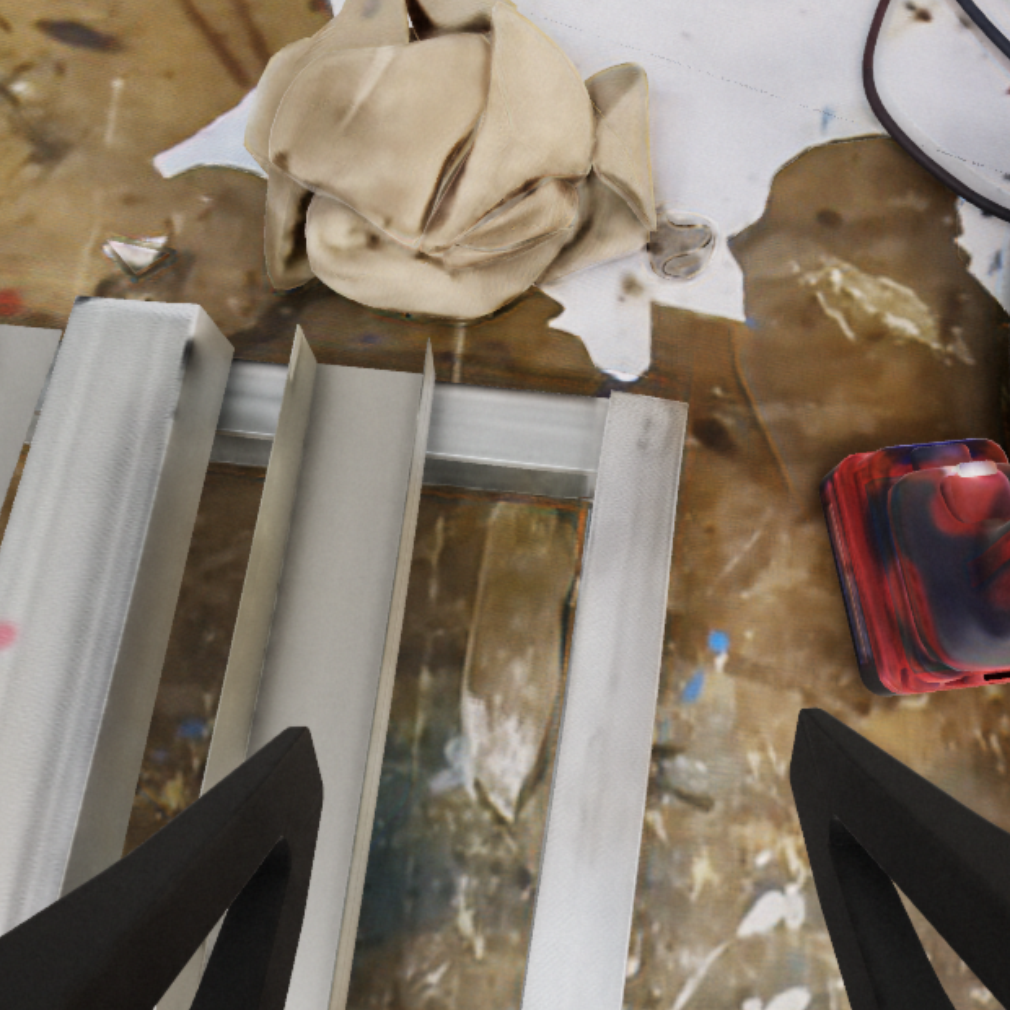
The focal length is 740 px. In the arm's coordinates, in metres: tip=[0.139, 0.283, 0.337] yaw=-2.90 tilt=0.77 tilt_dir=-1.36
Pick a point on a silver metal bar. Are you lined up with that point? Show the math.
Silver metal bar: at (610, 663)
Where the gripper would land, going straight down: (536, 739)
Offset right in the image ~ 0.030 m
Offset up in the image ~ 0.028 m
Image right, in the arm's axes = (cos(yaw), sin(yaw)) = (cos(-2.90), sin(-2.90)) = (-0.971, -0.239)
Image up, in the arm's axes = (-sin(yaw), cos(yaw)) = (0.239, -0.971)
Move = offset right * image right + offset up * image up = 0.030 * (-0.971, -0.239) + 0.028 * (0.239, -0.971) = (-0.022, -0.034) m
New position = tip + move = (0.139, 0.283) + (-0.022, -0.034) = (0.117, 0.249) m
Length of the move = sqrt((-0.022)**2 + (-0.034)**2) = 0.040 m
Lined up (within 0.02 m)? 0.040 >= 0.02, so no
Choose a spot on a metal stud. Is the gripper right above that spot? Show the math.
Metal stud: at (116, 466)
Where the gripper would land, going straight down: (536, 739)
Offset right in the image ~ -0.155 m
Offset up in the image ~ 0.104 m
Image right, in the arm's axes = (cos(yaw), sin(yaw)) = (cos(-2.90), sin(-2.90)) = (-0.971, -0.239)
Image up, in the arm's axes = (-sin(yaw), cos(yaw)) = (0.239, -0.971)
Move = offset right * image right + offset up * image up = -0.155 * (-0.971, -0.239) + 0.104 * (0.239, -0.971) = (0.175, -0.064) m
New position = tip + move = (0.139, 0.283) + (0.175, -0.064) = (0.314, 0.219) m
Length of the move = sqrt(0.175**2 + (-0.064)**2) = 0.186 m
Lined up (within 0.02 m)? 0.186 >= 0.02, so no
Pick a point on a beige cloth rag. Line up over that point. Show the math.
Beige cloth rag: at (435, 131)
Where the gripper would land, going straight down: (536, 739)
Offset right in the image ~ -0.036 m
Offset up in the image ~ 0.249 m
Image right, in the arm's axes = (cos(yaw), sin(yaw)) = (cos(-2.90), sin(-2.90)) = (-0.971, -0.239)
Image up, in the arm's axes = (-sin(yaw), cos(yaw)) = (0.239, -0.971)
Move = offset right * image right + offset up * image up = -0.036 * (-0.971, -0.239) + 0.249 * (0.239, -0.971) = (0.094, -0.233) m
New position = tip + move = (0.139, 0.283) + (0.094, -0.233) = (0.233, 0.050) m
Length of the move = sqrt(0.094**2 + (-0.233)**2) = 0.251 m
Already lined up (within 0.02 m)? 0.251 >= 0.02, so no
